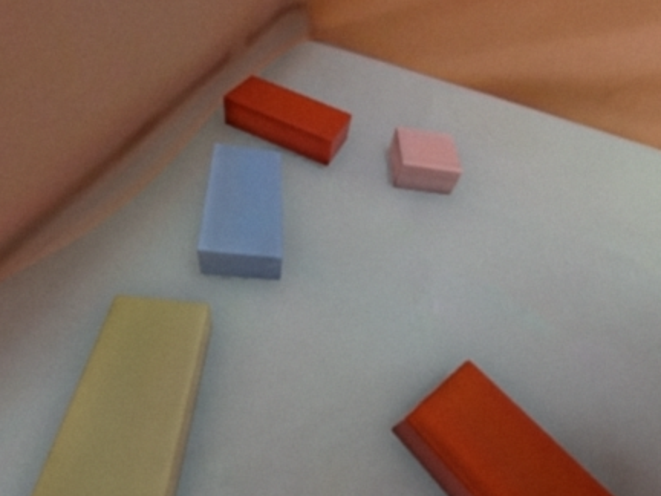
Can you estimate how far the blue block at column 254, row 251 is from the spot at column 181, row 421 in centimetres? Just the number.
5.5
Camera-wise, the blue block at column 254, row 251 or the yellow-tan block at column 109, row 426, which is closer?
yellow-tan block
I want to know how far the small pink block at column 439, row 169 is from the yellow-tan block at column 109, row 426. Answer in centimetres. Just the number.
15.8
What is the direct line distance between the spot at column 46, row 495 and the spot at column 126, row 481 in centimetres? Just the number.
1.5
